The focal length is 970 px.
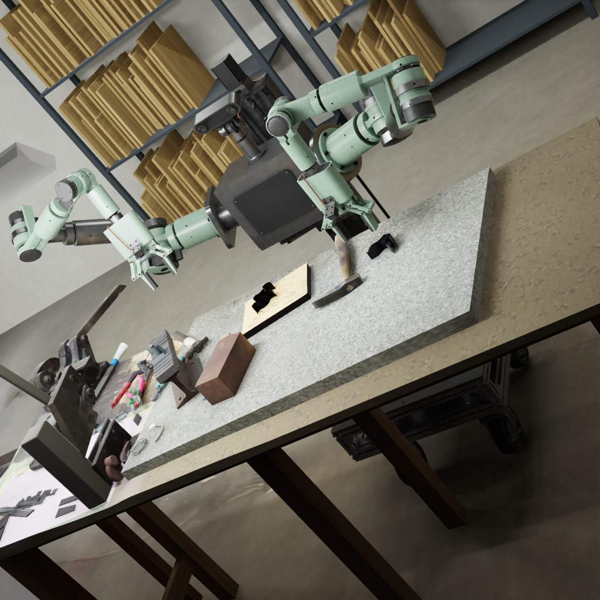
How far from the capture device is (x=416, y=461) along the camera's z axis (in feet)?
9.096

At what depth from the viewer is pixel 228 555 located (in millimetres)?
3520

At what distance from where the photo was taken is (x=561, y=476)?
108.74 inches

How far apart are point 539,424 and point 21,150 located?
1.877 metres

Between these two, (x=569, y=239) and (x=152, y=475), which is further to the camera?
(x=152, y=475)

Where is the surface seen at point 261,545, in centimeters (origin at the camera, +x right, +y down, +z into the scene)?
(-13.5, 86.9, 343.5)

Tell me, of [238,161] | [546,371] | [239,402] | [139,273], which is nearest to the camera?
[239,402]

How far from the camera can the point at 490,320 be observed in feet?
6.118

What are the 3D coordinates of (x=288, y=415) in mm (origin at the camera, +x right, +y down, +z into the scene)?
(-26, 247, 2082)

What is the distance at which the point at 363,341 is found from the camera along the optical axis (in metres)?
2.046

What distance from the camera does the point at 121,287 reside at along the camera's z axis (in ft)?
10.661

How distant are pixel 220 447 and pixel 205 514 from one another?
5.811ft

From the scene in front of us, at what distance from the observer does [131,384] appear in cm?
271.3

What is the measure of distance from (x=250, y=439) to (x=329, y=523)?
0.350m

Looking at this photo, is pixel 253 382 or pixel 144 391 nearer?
pixel 253 382

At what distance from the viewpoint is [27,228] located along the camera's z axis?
8.774 feet

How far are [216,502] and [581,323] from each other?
7.603ft
